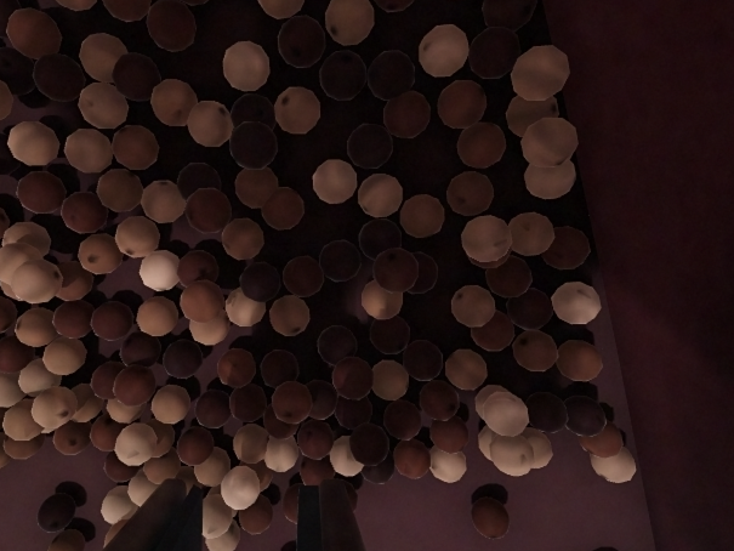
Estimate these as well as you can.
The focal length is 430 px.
Question: Quick one: depth of the bead near (x=586, y=361) in cm? Reply in plain English.
Answer: The bead near (x=586, y=361) is at a depth of 8.9 centimeters.

Question: Measure the straight-line distance from point (x=457, y=157) to the bead near (x=586, y=361). In cm, please. Reply in plain English.
Answer: From point (x=457, y=157) to the bead near (x=586, y=361) it is 4.5 centimeters.

Question: So how much further back is point (x=339, y=333) than point (x=710, y=285), then in cm? Reply in plain English.
Answer: Taking point (x=710, y=285) as the reference, point (x=339, y=333) is farther away by 2.0 centimeters.

Question: Is the gap between the camera and point (x=536, y=164) smaller than 9 centimeters? True or false?
Answer: True

